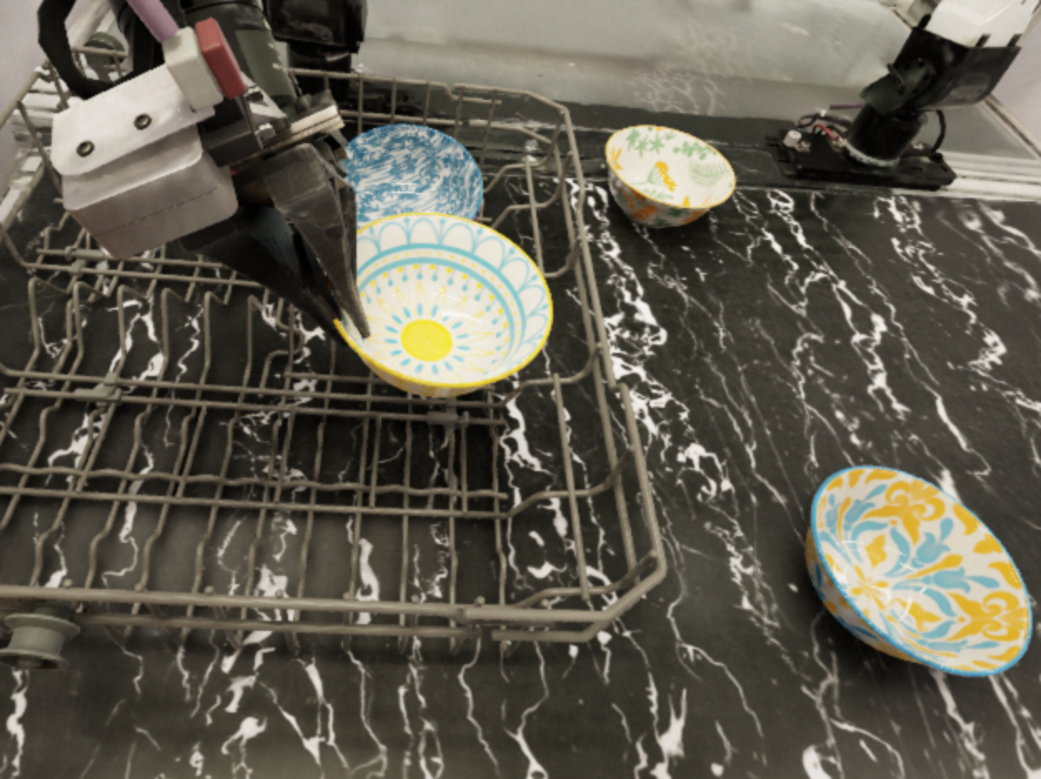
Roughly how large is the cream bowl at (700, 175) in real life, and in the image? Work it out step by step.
Real size ≈ 11.9 cm
Edge pixels: (609, 181), (730, 167)
Size in pixels = √((730 − 609)² + (181 − 167)²) = 122 px
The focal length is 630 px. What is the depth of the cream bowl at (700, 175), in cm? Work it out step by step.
Distance = focal length × real size / size in pixels = 630 × 11.9 / 122 = 61.5 cm
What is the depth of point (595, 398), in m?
0.481
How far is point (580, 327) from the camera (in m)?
0.525
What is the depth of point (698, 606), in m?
0.392
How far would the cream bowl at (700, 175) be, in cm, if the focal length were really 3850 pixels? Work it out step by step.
Distance = focal length × real size / size in pixels = 3850 × 11.9 / 122 = 375.5 cm
